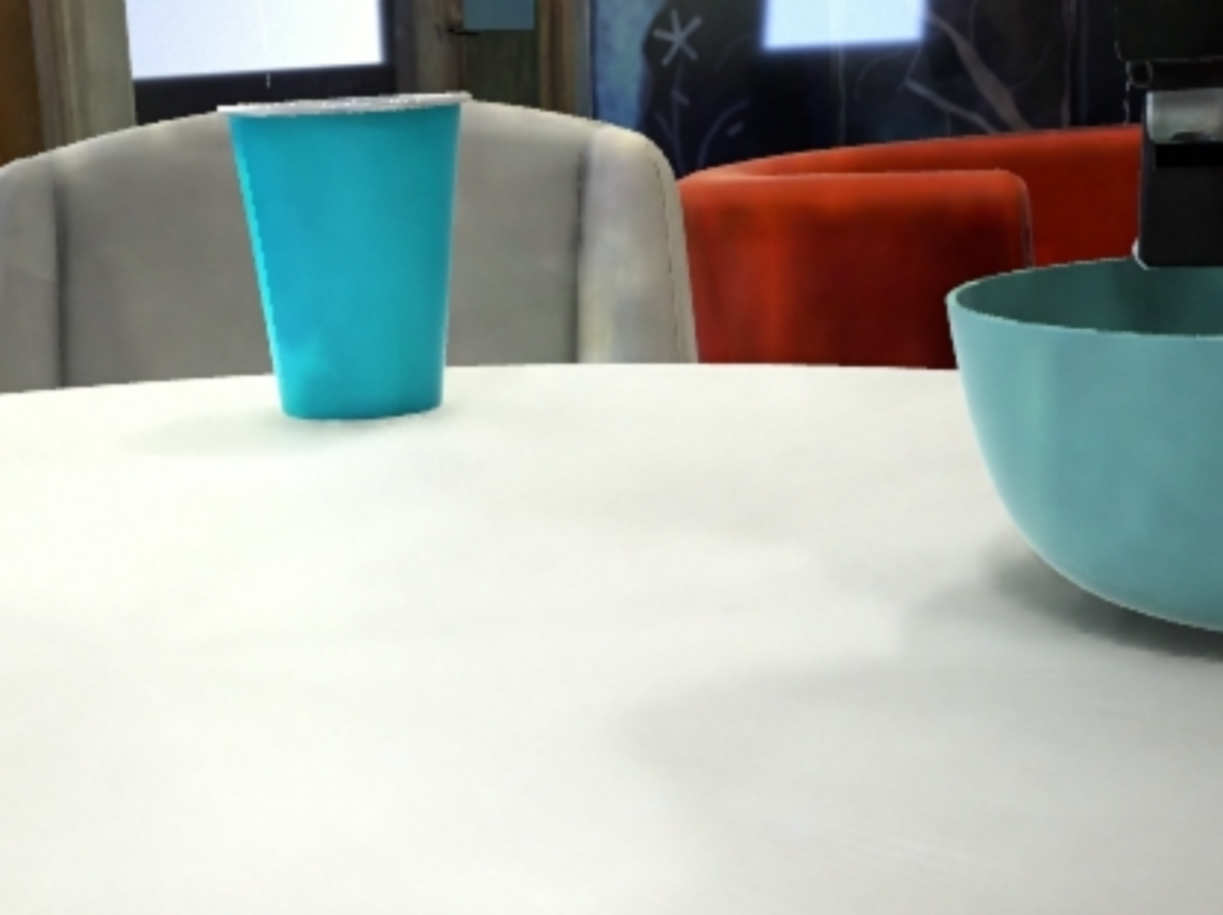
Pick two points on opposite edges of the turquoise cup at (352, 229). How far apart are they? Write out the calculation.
Actual span ≈ 11.8 cm
Edges: (344, 99), (364, 418)
Span in pixels = √((364 − 344)² + (418 − 99)²) = 320 px
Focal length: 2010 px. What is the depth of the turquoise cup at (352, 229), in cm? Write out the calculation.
Depth = focal length × actual span ÷ span in pixels = 2010 × 11.8 ÷ 320 = 74.1 cm
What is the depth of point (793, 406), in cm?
73.9
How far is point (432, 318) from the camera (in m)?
0.763
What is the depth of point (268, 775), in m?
0.380
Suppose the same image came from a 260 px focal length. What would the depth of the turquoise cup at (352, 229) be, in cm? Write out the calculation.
Depth = focal length × actual span ÷ span in pixels = 260 × 11.8 ÷ 320 = 9.6 cm
